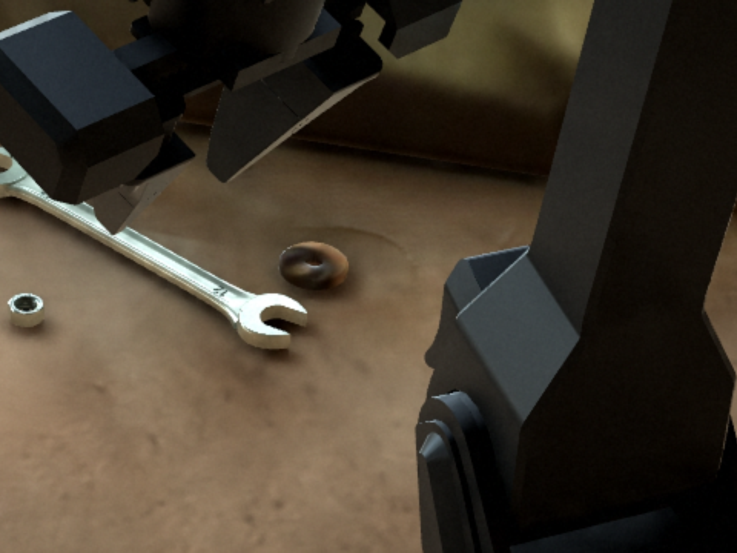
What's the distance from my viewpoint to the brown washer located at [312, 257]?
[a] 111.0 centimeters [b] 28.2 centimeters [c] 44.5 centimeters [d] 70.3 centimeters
a
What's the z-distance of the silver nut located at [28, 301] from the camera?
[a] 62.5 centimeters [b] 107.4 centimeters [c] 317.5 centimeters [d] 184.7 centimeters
b
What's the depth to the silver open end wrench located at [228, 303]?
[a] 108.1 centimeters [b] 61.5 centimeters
a
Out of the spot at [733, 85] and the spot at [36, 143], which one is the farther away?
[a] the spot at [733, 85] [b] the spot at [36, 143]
b
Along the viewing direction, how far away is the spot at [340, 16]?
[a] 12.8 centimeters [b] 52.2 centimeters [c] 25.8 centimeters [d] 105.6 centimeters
d
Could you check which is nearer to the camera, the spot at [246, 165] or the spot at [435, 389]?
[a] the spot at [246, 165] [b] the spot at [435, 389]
b
